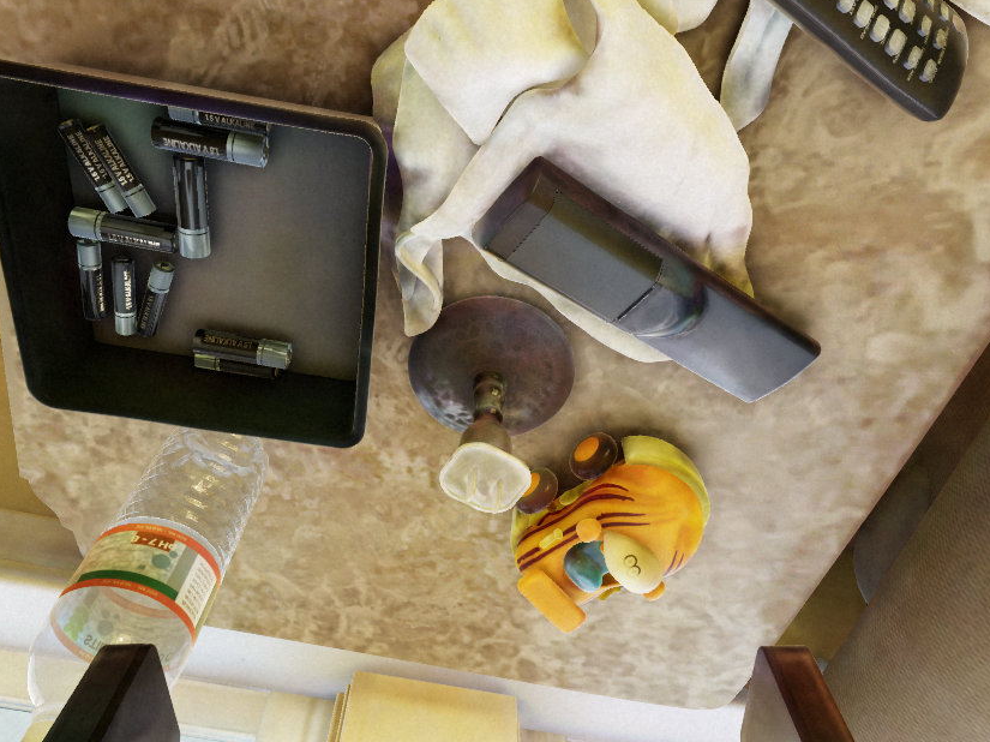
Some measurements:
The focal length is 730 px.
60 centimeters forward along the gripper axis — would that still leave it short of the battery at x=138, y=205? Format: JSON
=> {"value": false}
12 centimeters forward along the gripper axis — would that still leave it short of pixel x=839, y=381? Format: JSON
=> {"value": true}
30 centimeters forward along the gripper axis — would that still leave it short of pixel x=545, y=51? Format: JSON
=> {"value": false}
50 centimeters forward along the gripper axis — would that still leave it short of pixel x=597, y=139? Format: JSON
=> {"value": false}
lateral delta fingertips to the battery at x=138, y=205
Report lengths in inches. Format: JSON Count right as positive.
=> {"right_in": -6.5}
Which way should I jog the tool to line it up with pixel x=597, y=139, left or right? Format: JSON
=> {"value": "right"}
